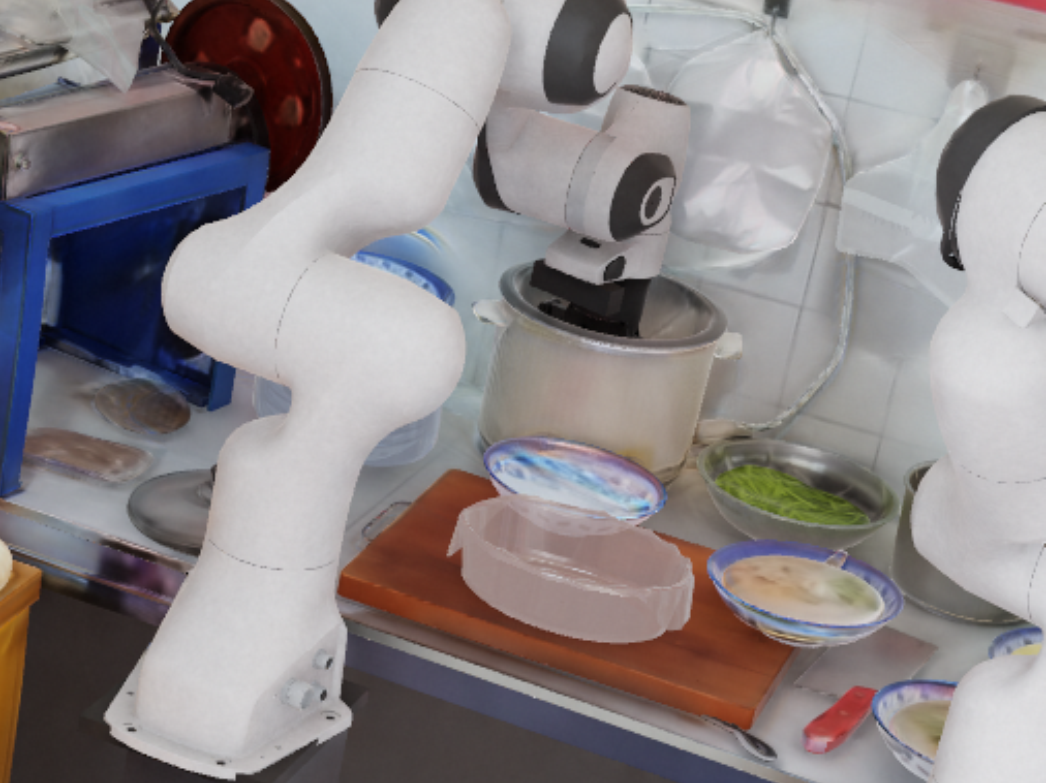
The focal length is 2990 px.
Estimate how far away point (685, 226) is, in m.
2.953
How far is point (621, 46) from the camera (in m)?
2.410
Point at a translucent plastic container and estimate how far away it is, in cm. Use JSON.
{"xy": [559, 550], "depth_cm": 274.4}
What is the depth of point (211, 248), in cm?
233.4
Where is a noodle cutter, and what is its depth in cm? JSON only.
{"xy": [141, 149], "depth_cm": 281.8}
